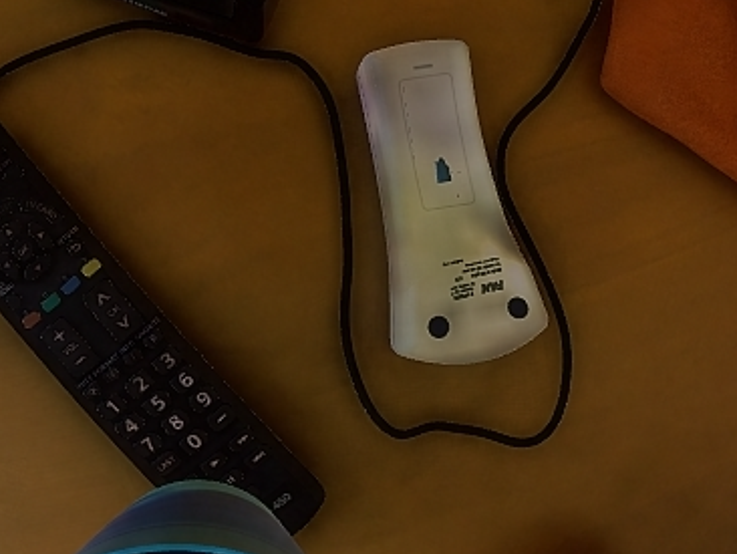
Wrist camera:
whether the surface at (591, 542) is farther from the viewer than the white fan remote control near (496, 303)
A) Yes
B) No
A) Yes

whether the surface at (121, 319) is farther from the viewer than the surface at (508, 450)
A) Yes
B) No
B) No

whether the black remote control near (9, 206) is farther from the viewer than the surface at (313, 446)
A) No
B) Yes
A) No

Estimate how far the white fan remote control near (496, 303) lies from the black remote control near (9, 206) in the physical scene.
A) 19.6 centimetres
B) 11.7 centimetres
A) 19.6 centimetres

Does the surface at (321, 186) lie beyond 20 centimetres of the camera?
A) Yes
B) No
A) Yes

what depth is the surface at (629, 13) at
A) 94.7 centimetres
B) 31.1 centimetres
C) 54.3 centimetres
B) 31.1 centimetres

need distance the surface at (629, 13) to the surface at (508, 450)
A) 33.1 centimetres
B) 52.2 centimetres
C) 82.3 centimetres
D) 21.0 centimetres
D) 21.0 centimetres

what depth is the surface at (655, 47) at
A) 21.9 centimetres
B) 31.0 centimetres
B) 31.0 centimetres

